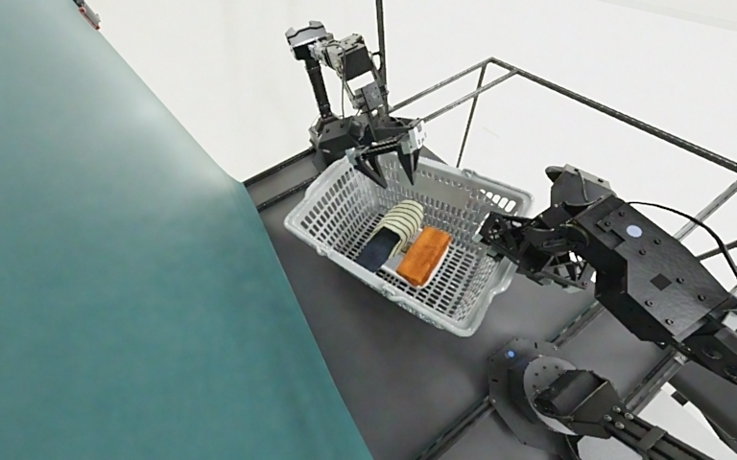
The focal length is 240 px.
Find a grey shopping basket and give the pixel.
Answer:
(475, 318)

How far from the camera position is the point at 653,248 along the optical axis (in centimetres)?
20.1

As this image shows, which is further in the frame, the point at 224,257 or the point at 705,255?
the point at 705,255

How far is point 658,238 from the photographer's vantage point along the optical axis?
0.203 m

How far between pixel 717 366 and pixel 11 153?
0.582 meters

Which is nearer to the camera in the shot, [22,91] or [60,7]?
[22,91]

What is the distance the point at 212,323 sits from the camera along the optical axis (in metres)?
0.311

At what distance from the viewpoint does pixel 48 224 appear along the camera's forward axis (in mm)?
189

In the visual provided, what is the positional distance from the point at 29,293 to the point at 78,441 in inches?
3.77

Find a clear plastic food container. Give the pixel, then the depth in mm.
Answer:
[393, 264], 631 mm

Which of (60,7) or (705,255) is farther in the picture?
(705,255)

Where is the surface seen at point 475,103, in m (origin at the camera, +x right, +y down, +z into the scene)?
(0.635, -0.749, 1.425)

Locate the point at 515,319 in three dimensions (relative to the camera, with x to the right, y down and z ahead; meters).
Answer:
(0.381, 0.232, 0.621)

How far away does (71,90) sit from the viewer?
1.042ft

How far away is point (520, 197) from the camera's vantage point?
1.610ft

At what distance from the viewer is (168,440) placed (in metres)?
0.181

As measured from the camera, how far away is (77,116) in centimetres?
29.9

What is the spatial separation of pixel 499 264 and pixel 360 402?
0.453 metres

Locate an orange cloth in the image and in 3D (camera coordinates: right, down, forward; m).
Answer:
[416,259], at (0.121, 0.073, 0.602)

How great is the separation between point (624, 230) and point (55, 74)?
65.9 cm
